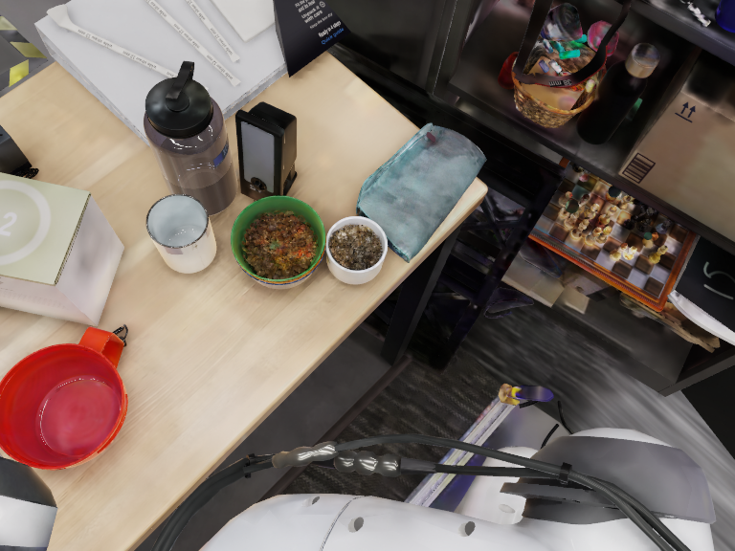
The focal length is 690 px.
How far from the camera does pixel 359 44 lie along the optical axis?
1.454 m

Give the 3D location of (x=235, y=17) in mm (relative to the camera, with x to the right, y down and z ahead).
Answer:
(-192, -378, 1020)

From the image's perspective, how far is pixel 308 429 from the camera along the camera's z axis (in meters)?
1.833

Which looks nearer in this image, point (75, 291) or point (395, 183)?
point (75, 291)

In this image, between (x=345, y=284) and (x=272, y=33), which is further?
(x=272, y=33)

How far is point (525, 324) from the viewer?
1995 millimetres

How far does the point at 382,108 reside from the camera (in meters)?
1.042

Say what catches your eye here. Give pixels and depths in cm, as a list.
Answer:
- green bowl [295,203]: 91.0 cm
- white mug [182,237]: 93.3 cm
- red measuring bowl [59,393]: 85.7 cm

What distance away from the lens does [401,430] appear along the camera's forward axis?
72.88 inches

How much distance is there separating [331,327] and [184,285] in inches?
7.93

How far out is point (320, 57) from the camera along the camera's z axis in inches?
42.00

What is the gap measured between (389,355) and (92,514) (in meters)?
1.074

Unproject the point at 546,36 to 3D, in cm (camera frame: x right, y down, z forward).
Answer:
(33.7, -44.8, 127.3)

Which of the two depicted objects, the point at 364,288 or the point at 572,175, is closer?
the point at 364,288

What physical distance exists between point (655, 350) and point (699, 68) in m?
0.975

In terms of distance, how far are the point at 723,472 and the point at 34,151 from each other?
1.862 meters

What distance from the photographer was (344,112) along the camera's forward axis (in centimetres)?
103.4

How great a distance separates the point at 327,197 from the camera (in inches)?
38.60
